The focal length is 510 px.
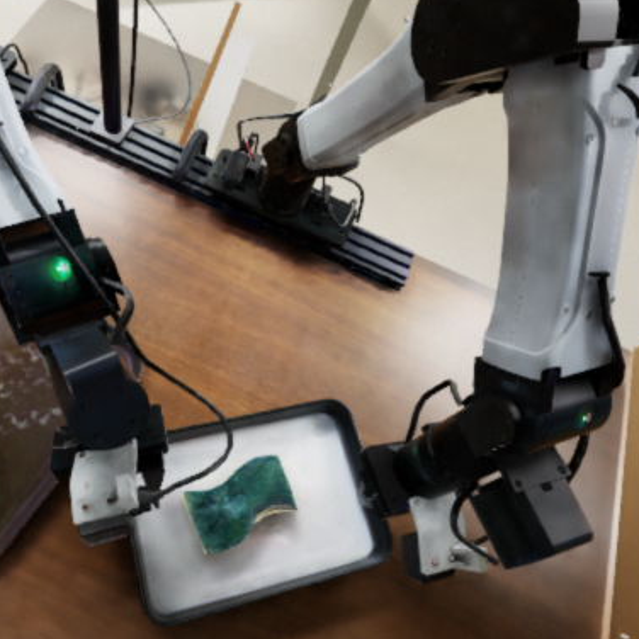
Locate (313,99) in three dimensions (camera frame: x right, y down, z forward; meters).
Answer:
(-0.056, -0.734, 1.888)

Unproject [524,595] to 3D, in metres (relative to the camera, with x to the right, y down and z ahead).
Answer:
(0.229, 0.326, 0.603)

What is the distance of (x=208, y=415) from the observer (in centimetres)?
56.9

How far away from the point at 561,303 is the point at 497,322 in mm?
44

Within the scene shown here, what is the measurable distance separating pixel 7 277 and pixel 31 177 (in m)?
0.07

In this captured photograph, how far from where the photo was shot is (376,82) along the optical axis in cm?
44.9

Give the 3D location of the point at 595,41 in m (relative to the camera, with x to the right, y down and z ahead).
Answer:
(0.124, -0.127, 0.291)

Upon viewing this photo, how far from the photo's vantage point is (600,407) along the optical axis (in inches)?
14.84

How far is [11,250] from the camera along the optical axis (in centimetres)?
32.9

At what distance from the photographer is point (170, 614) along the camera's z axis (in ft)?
1.46

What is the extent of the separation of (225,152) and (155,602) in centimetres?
56.0

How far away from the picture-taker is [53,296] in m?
0.34

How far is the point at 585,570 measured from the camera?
0.65 metres

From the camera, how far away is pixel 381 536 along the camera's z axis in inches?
21.36

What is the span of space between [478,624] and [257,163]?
0.61 meters

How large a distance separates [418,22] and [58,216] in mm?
269

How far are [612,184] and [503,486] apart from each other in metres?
0.22

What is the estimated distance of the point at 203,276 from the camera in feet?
2.14
